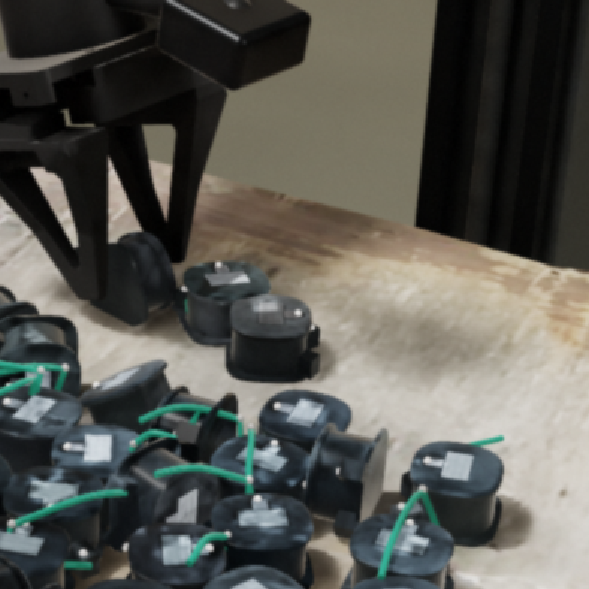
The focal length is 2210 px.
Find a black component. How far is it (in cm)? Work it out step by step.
Position in the image: (144, 266)
Edges: (126, 322), (153, 235)
Size in pixels = sqrt((153 - 126)^2 + (322 - 235)^2) = 91 px
Real size ≈ 3.8 cm
Depth = focal length * real size / size in pixels = 2210 * 3.8 / 91 = 92.3 cm
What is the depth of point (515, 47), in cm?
137.9
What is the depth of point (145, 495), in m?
0.759
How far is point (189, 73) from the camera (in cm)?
88.5
